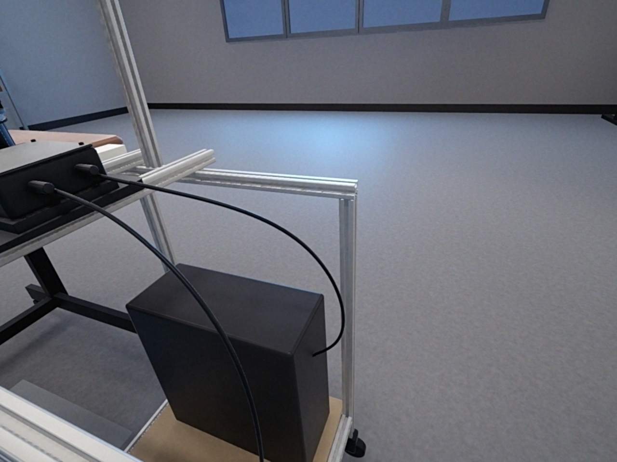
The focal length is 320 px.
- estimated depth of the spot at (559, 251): 1.26 meters
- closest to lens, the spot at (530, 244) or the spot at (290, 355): The spot at (290, 355)
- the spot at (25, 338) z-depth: 1.00 meters
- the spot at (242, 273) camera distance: 1.24 meters
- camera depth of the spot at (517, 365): 0.83 meters
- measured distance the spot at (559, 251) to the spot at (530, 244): 0.10 meters
